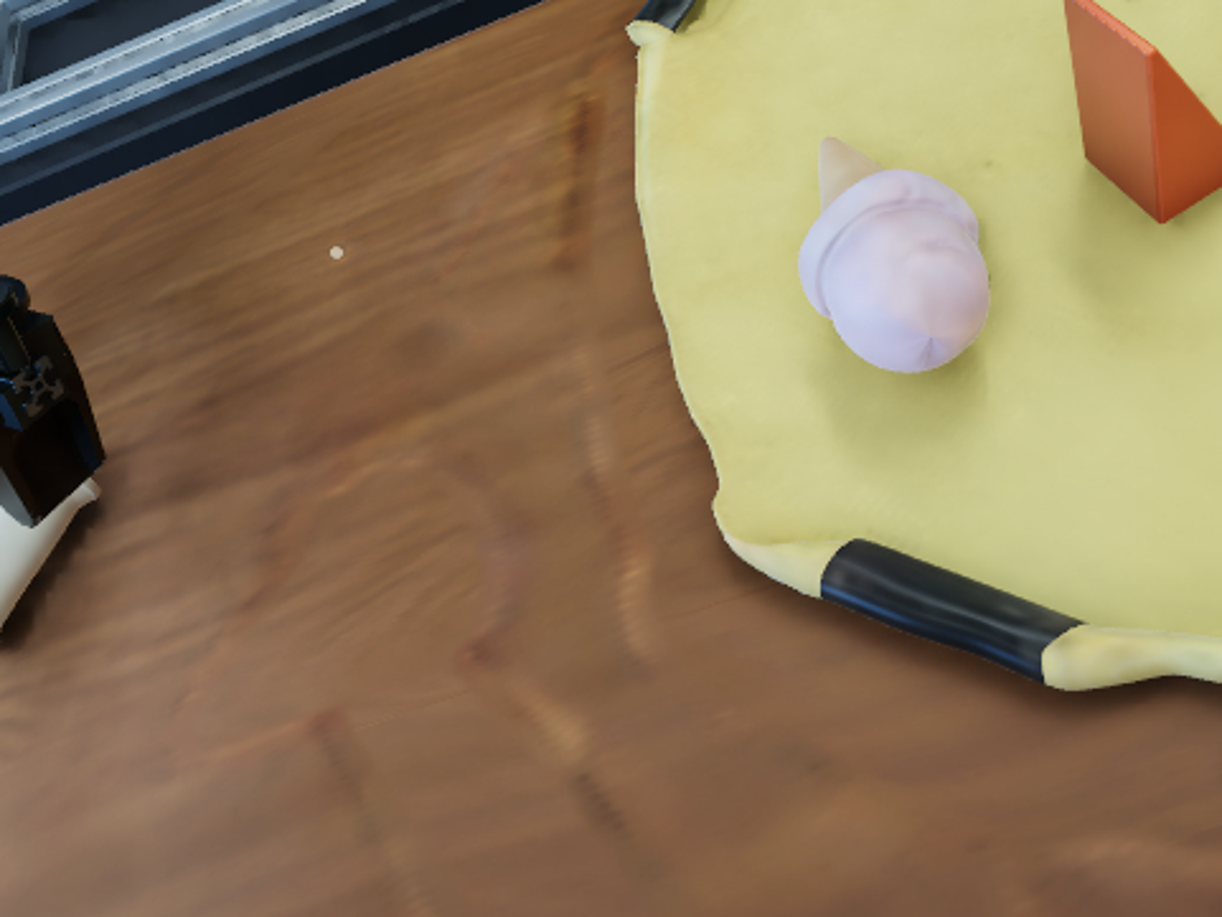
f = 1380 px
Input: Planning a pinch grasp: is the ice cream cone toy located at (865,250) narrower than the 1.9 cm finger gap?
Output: nope
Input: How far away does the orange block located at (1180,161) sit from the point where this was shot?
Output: The depth is 30.8 cm.
